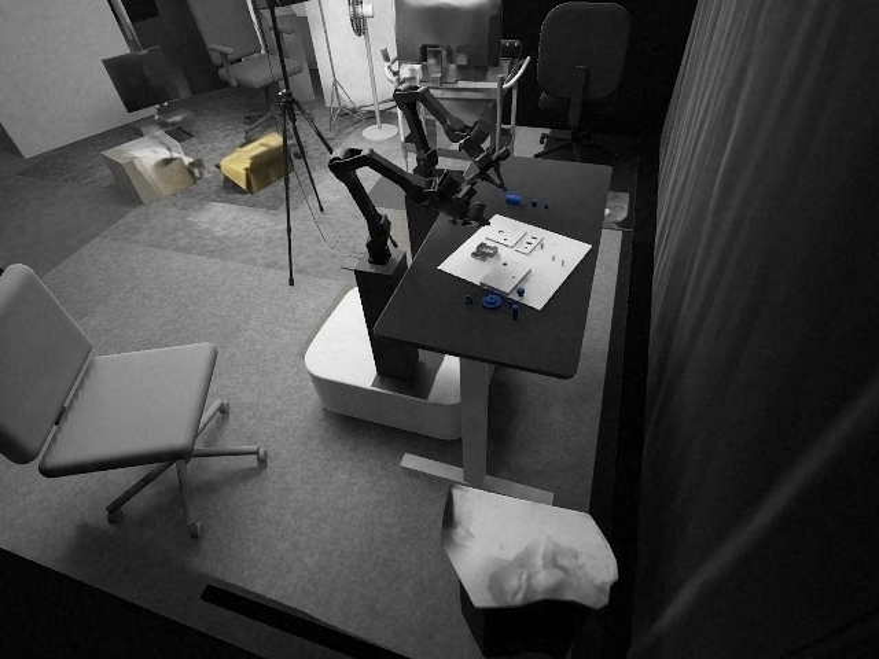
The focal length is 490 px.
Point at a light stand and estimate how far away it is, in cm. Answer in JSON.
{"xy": [290, 100], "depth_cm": 254.3}
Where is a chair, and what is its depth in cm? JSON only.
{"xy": [144, 408], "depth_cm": 173.9}
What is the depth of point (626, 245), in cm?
311.8
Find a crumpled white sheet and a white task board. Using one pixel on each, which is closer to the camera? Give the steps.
Crumpled white sheet: at (474, 532), depth ≈ 128.4 cm
White task board: at (508, 262), depth ≈ 162.0 cm
Comparison: 128.4 < 162.0
Closer: crumpled white sheet
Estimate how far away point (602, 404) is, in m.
2.28
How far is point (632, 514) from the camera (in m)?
1.89
